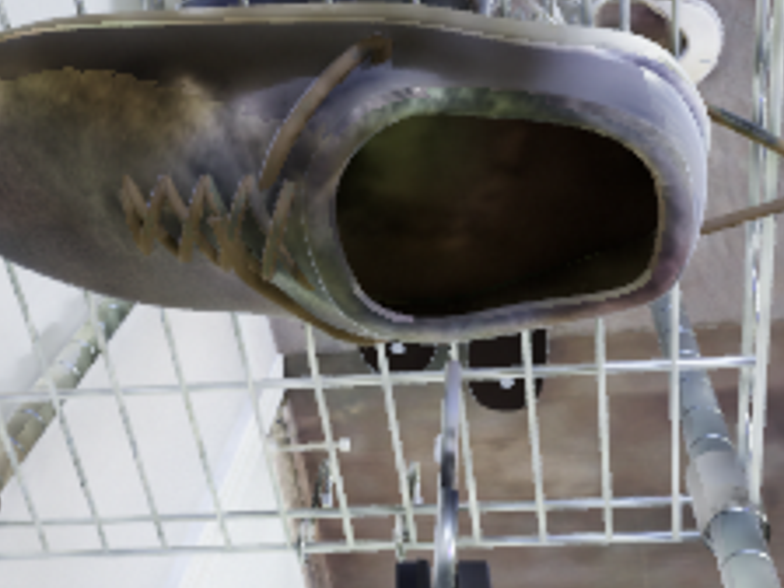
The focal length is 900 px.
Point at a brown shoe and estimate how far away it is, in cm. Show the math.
Pixel: (344, 204)
Edges: (388, 3), (388, 343)
Apparent size = 343 - 3 = 340 px
Actual size ≈ 11.1 cm
Distance = focal length * actual size / apparent size = 900 * 11.1 / 340 = 29.4 cm
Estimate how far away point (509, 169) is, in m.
0.302
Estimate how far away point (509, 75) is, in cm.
25.6
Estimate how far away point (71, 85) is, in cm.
27.7
